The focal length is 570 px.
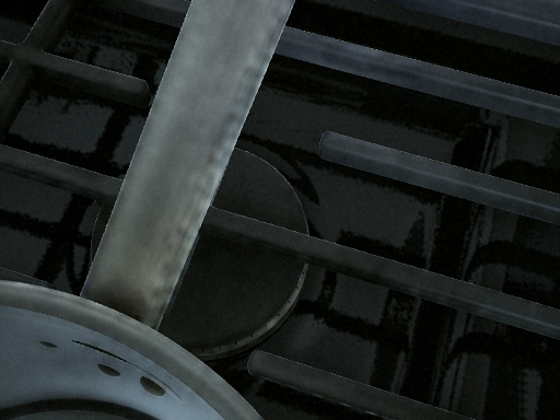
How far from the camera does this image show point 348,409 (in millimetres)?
273

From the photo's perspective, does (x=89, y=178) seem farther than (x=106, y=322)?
Yes

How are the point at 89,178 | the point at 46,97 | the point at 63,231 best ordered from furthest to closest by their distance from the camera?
the point at 46,97, the point at 63,231, the point at 89,178

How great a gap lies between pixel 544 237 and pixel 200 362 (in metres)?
0.215

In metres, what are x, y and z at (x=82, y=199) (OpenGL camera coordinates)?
(-0.108, 0.006, -0.312)

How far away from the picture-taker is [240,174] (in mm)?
285

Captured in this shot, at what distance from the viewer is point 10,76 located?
0.266 meters

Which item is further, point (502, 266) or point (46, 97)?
point (46, 97)

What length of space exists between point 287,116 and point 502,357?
0.567 feet

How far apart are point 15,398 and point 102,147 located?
16.3 cm

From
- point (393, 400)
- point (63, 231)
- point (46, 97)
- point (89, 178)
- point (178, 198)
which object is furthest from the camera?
point (46, 97)

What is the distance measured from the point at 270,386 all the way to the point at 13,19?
0.275 meters

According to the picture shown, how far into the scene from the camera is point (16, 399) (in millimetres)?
198

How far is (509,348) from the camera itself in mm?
258

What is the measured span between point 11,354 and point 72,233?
0.153 meters

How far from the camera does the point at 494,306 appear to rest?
227 millimetres

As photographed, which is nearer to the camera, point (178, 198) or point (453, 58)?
point (178, 198)

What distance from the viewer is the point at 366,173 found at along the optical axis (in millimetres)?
320

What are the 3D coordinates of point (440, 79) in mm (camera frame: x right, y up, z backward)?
(75, 61, -269)

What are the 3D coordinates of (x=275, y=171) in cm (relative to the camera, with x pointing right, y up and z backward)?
(-0.2, 1.9, -28.7)

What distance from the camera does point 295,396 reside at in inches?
10.83

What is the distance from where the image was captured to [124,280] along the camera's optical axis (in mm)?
137

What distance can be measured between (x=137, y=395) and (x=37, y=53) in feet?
0.581
